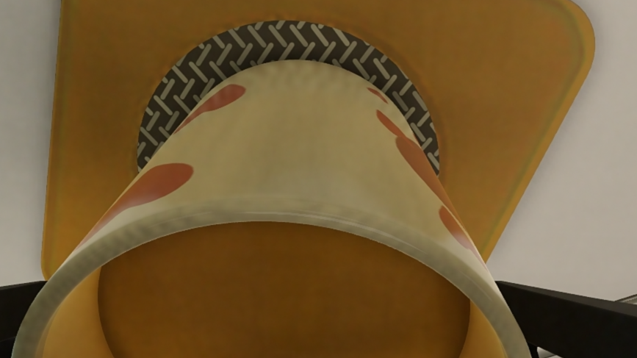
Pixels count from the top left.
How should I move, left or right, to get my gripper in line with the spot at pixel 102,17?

I'd say left.

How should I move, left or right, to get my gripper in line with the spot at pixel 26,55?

I'd say left.

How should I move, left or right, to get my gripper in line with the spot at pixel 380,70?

I'd say right.

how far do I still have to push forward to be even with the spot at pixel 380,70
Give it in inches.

Close to 2.0 in.

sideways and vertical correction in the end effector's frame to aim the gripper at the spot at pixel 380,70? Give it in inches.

Move 1.2 in right and 2.0 in up.

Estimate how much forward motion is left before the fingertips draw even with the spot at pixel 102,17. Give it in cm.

About 5.0 cm, forward only.

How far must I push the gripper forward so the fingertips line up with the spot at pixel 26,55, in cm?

5.6 cm or so.

